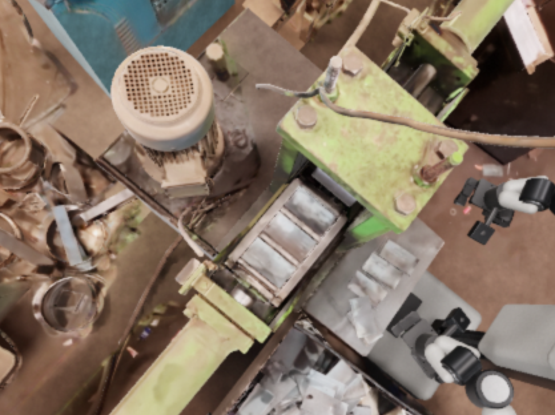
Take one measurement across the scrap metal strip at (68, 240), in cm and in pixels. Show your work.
True size ≈ 26.1 cm
Edges: (57, 206), (77, 264)
Apparent size = sqrt((77 - 57)^2 + (264 - 206)^2) = 61 px
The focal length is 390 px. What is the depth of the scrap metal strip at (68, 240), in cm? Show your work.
Distance from the camera = focal length * true size / apparent size = 390 * 26.1 / 61 = 166.9 cm
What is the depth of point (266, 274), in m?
0.877
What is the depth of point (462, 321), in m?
0.815
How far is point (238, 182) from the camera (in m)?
1.141
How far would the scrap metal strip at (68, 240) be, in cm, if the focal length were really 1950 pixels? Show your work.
Distance from the camera = focal length * true size / apparent size = 1950 * 26.1 / 61 = 834.3 cm
